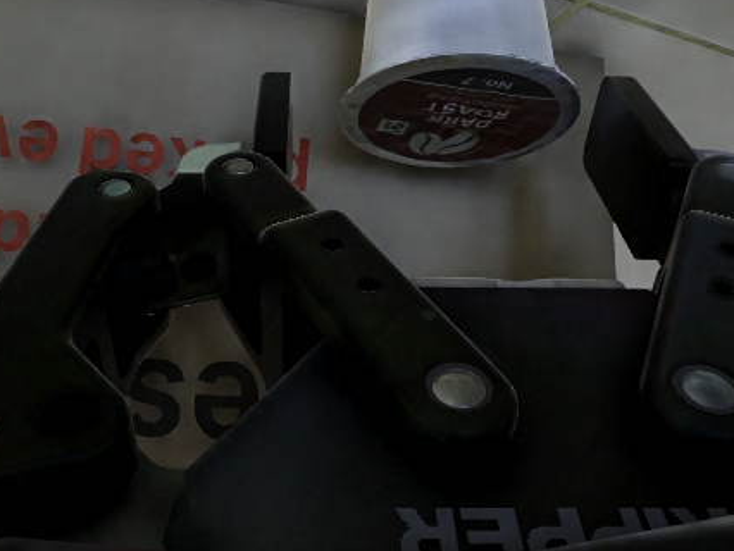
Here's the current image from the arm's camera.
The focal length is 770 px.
[request] What depth would a depth sensor at the camera report for the small white cup at (426, 43)?
[reply] Roughly 145 millimeters
[request] From the camera, how far is the spot at (597, 312)?
[reply] Roughly 100 millimeters
[request] Ranking the spot at (486, 515) and the spot at (359, 183) by distance from the camera, which comes out farther?
[reply] The spot at (359, 183)
[request] distance from camera to the spot at (421, 371)?
[reply] Roughly 81 millimeters
[request] Determine whether the spot at (603, 181) is positioned at a distance of less than 94 millimeters from the camera. Answer yes or no.
[reply] No
[request] Calculate the distance from the spot at (357, 55) to the small white cup at (426, 43).
[reply] Roughly 55 millimeters
[request] Where along the depth axis is the spot at (357, 55), counting from the camera?
[reply] Roughly 196 millimeters
